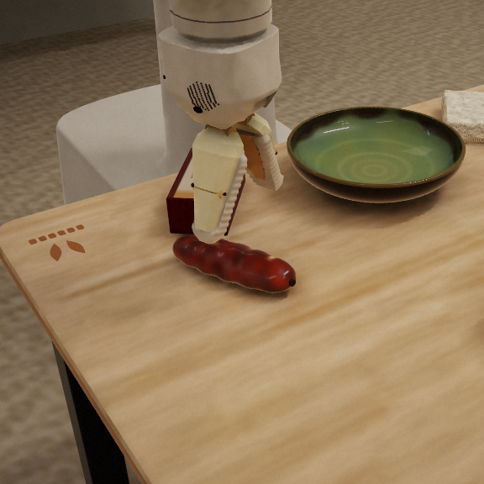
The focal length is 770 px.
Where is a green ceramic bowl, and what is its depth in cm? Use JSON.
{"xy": [345, 148], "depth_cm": 92.8}
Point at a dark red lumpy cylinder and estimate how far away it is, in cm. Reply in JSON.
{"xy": [206, 260], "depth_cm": 71.8}
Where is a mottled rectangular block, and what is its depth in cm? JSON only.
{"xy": [481, 128], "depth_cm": 96.5}
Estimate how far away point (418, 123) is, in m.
0.940
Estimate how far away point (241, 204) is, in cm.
84.7
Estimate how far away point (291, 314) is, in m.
0.685
